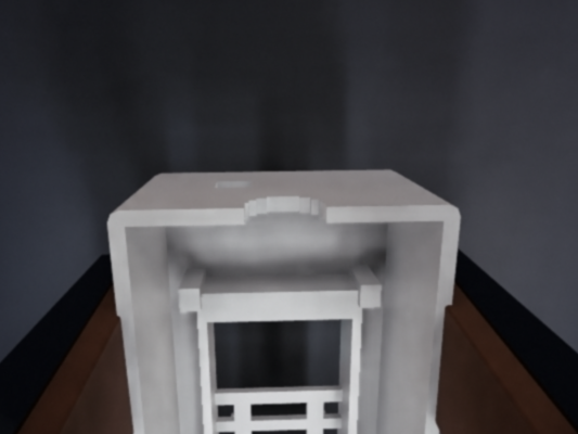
Point (x=117, y=286) is how far from the camera?
Answer: Relative to the camera, point (x=117, y=286) sits at a depth of 0.064 m.
Estimate the distance between the camera and point (x=241, y=288).
Answer: The range from the camera to point (x=241, y=288) is 0.082 m.
How far away from the viewer does point (x=148, y=89) sit?
Answer: The camera sees point (x=148, y=89) at a depth of 0.116 m.
what depth is point (x=124, y=425) at
Answer: By my estimate, point (x=124, y=425) is 0.064 m from the camera.
For this image, determine the depth of point (x=465, y=27).
Answer: By my estimate, point (x=465, y=27) is 0.115 m from the camera.
point (x=172, y=99) further than 0.2 m from cam
Write 1 for yes and 0 for no.
Answer: 0
